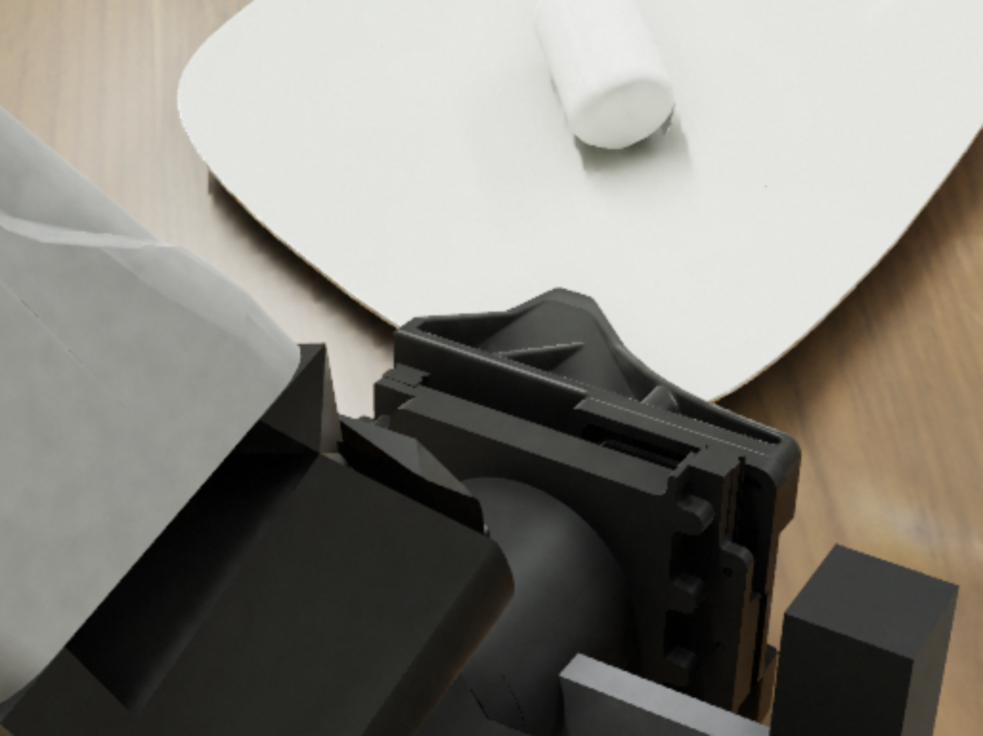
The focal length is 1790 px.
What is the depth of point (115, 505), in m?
0.231
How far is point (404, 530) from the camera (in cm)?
26.3
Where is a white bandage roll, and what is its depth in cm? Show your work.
Location: (586, 48)
Opposite edges: (552, 78), (653, 41)
Apparent size = √((653 − 552)² + (78 − 41)²) = 108 px
Actual size ≈ 3.3 cm
Depth = focal length × actual size / apparent size = 1790 × 3.3 / 108 = 54.7 cm
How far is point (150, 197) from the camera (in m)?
0.547
